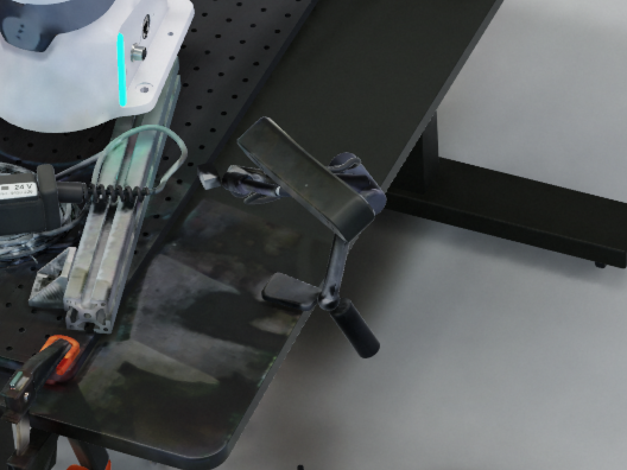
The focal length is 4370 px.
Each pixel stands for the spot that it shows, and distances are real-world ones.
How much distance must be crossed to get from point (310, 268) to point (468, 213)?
3.577 feet

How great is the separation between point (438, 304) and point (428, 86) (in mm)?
916

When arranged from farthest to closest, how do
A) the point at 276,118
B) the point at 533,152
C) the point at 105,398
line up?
the point at 533,152
the point at 276,118
the point at 105,398

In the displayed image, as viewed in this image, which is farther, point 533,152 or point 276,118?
point 533,152

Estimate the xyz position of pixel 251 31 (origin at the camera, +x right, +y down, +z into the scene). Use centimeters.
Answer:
(-5.9, -19.2, 410.8)

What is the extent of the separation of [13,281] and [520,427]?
1.067m

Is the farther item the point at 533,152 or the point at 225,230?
the point at 533,152

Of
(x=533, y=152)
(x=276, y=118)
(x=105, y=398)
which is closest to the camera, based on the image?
(x=105, y=398)

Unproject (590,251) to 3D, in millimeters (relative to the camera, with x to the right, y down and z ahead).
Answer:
(312, 18, 4915)

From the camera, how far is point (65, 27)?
3.869m

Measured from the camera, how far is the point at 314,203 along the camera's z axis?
350.7 cm

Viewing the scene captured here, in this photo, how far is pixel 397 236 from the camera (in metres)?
5.033

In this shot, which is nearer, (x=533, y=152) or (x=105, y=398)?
(x=105, y=398)

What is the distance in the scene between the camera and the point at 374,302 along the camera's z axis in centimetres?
495.6

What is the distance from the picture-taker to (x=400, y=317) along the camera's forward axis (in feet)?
16.192

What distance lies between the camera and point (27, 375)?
12.255 ft

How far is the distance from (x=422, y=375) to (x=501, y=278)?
17.8 centimetres

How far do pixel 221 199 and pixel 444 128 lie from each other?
1.235 meters

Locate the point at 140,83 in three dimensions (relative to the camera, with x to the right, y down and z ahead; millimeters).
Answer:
(-157, -138, 3966)

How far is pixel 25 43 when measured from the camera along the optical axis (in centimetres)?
388.4

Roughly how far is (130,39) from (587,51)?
4.611ft

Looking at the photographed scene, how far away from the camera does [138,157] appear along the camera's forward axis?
392.4 cm

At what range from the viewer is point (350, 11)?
4.144m
